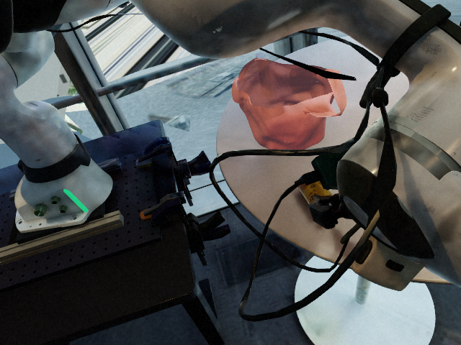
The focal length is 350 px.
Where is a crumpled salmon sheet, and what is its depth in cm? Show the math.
Pixel: (263, 79)
Endpoints: (232, 90), (325, 121)
Size in the image = √((325 − 232)² + (121 − 90)²) = 98 px
True size ≈ 23.2 cm
Distance from the camera = focal length × true size ÷ size in the image = 350 × 23.2 ÷ 98 = 82.9 cm
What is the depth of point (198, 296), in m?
1.186
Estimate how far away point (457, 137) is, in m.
0.264
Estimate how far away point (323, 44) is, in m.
1.190
